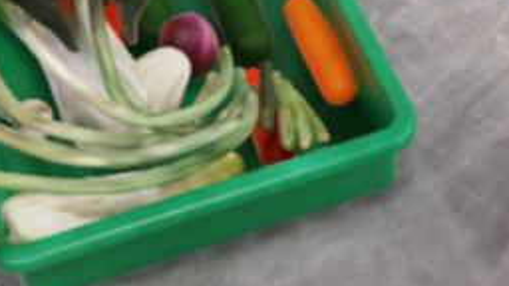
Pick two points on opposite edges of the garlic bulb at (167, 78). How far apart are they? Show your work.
True span ≈ 3.4 cm
Opposite edges: (152, 51), (180, 100)
Span in pixels = √((180 - 152)² + (100 - 51)²) = 56 px
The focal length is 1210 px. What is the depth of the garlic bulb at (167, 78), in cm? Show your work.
Distance = focal length · true span / span in pixels = 1210 · 3.4 / 56 = 73.5 cm
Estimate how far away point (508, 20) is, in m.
0.803
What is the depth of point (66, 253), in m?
0.634
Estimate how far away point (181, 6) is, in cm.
82.3
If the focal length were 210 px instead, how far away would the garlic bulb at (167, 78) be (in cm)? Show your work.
Distance = focal length · true span / span in pixels = 210 · 3.4 / 56 = 12.8 cm
